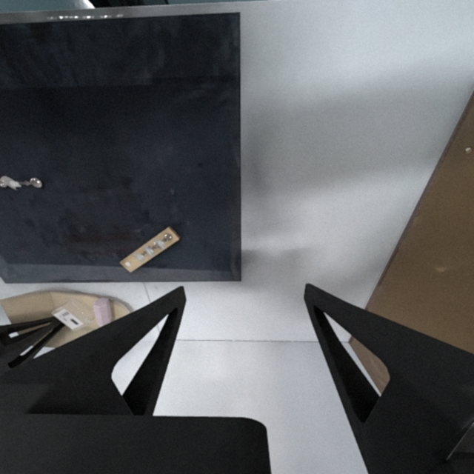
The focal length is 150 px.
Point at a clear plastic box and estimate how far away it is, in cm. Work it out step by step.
Position in the image: (73, 313)
Edge pixels: (62, 304), (85, 325)
Apparent span = √((85 - 62)² + (325 - 304)²) = 31 px
True span ≈ 5.6 cm
Depth = focal length · true span / apparent span = 150 · 5.6 / 31 = 27.1 cm
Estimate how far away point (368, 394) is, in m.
0.069
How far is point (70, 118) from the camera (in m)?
0.183
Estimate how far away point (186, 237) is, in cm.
24.1
